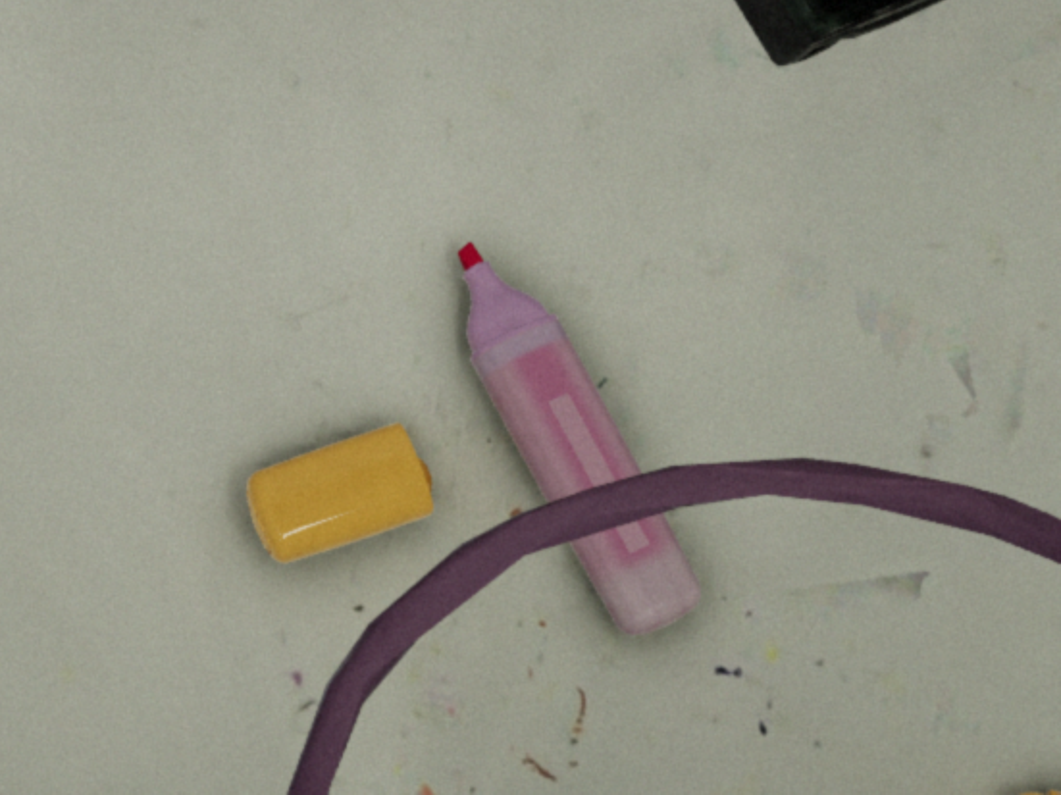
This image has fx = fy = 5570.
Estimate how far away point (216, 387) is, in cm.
135.0
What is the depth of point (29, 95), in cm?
136.9
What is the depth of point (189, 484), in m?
1.341
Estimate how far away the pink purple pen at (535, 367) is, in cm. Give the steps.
True size ≈ 2.4 cm
Edge pixels: (489, 394), (573, 347)
Apparent size = √((573 − 489)² + (394 − 347)²) = 96 px
Distance = focal length × true size / apparent size = 5570 × 2.4 / 96 = 139.2 cm
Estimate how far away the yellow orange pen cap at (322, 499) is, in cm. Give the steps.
True size ≈ 4.4 cm
Edge pixels: (252, 523), (425, 465)
Apparent size = √((425 − 252)² + (523 − 465)²) = 182 px
Distance = focal length × true size / apparent size = 5570 × 4.4 / 182 = 134.7 cm
